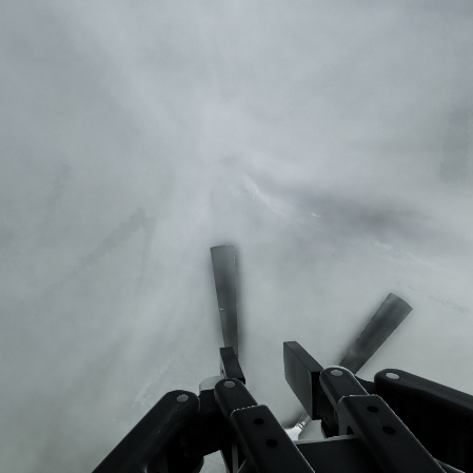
Which vertical adjustment, up or down in the camera picture, aims the jaws straight at the spot at (171, 112)?
Answer: Up
Quick one: lateral offset from the jaws to the spot at (171, 112)?
Answer: 4.6 centimetres to the left
